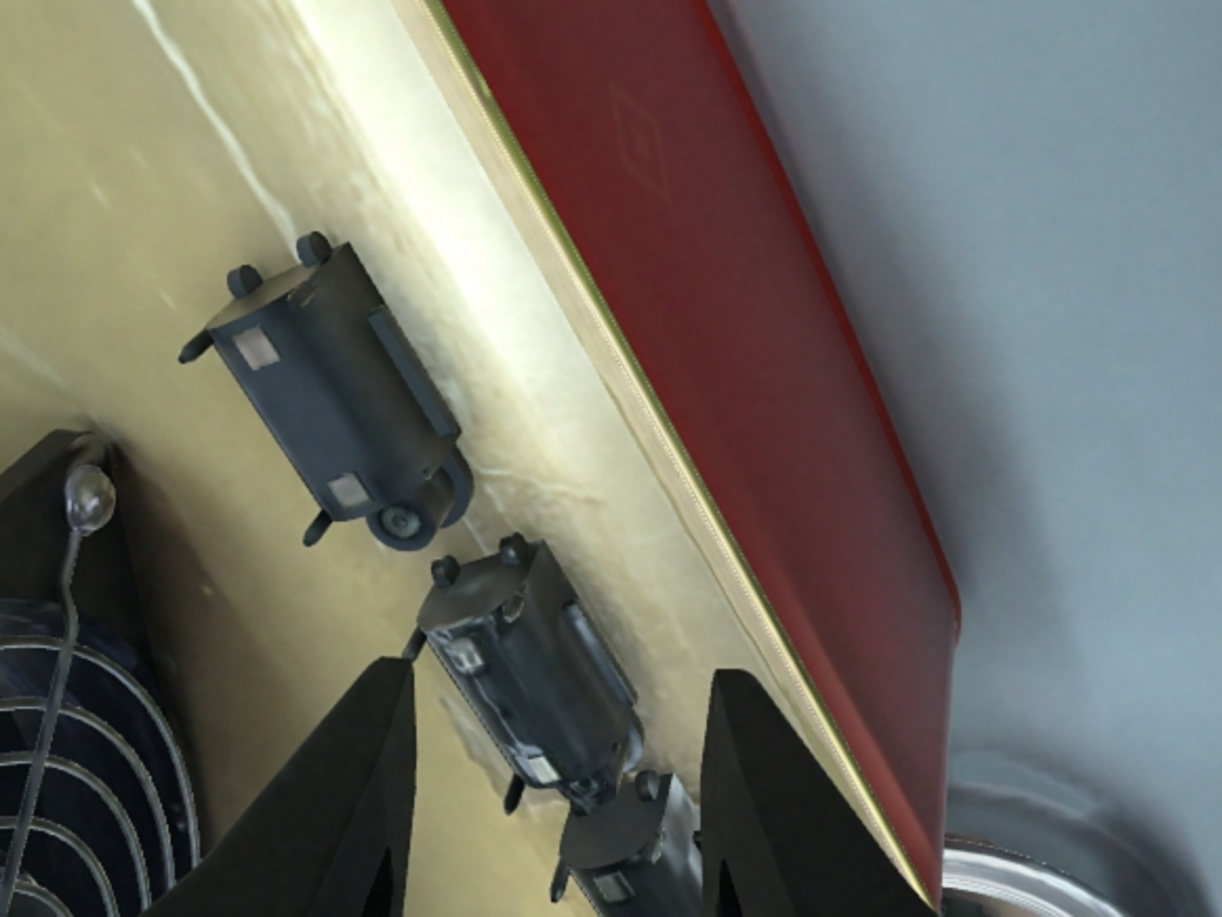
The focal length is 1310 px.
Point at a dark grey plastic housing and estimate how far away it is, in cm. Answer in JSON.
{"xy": [516, 602], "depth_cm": 14.7}
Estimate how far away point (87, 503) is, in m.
0.156
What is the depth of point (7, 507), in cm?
14.6
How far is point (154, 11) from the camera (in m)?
0.134
